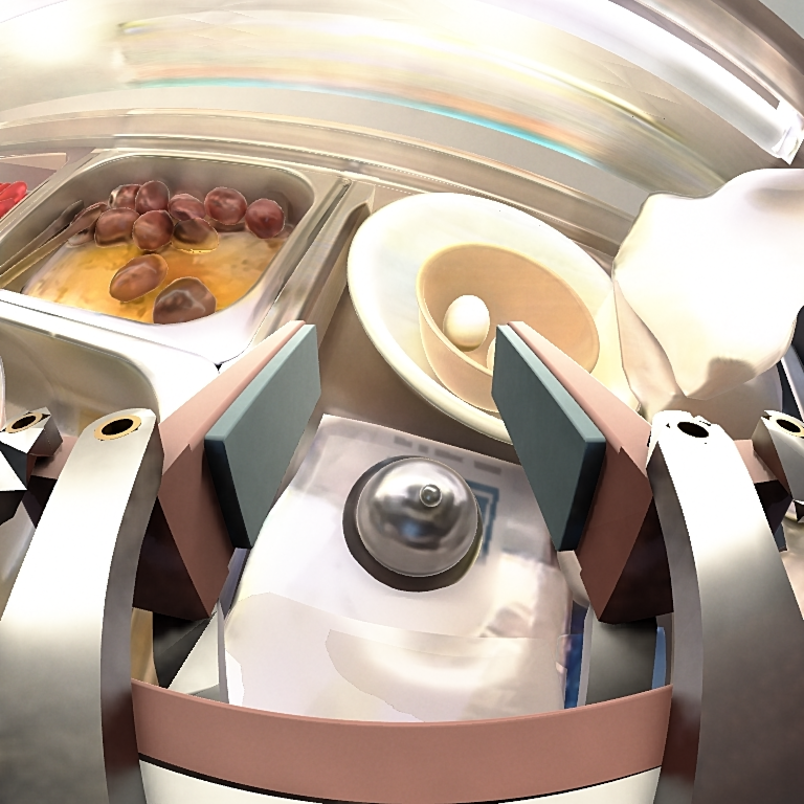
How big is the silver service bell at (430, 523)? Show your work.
Physical span ≈ 8.3 cm
Edges: (342, 523), (482, 523)
Span in pixels = 482 - 342 = 140 px
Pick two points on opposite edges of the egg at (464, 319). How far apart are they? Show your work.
Physical span ≈ 4.0 cm
Edges: (450, 305), (484, 339)
Span in pixels = √((484 - 450)² + (339 - 305)²) = 48 px
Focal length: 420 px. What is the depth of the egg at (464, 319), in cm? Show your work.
Depth = focal length · physical span / span in pixels = 420 · 4.0 / 48 = 35.0 cm
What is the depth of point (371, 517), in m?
0.21
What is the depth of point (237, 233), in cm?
39.1
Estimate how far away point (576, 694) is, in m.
0.20
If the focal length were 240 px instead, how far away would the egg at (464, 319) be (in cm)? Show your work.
Depth = focal length · physical span / span in pixels = 240 · 4.0 / 48 = 20.0 cm
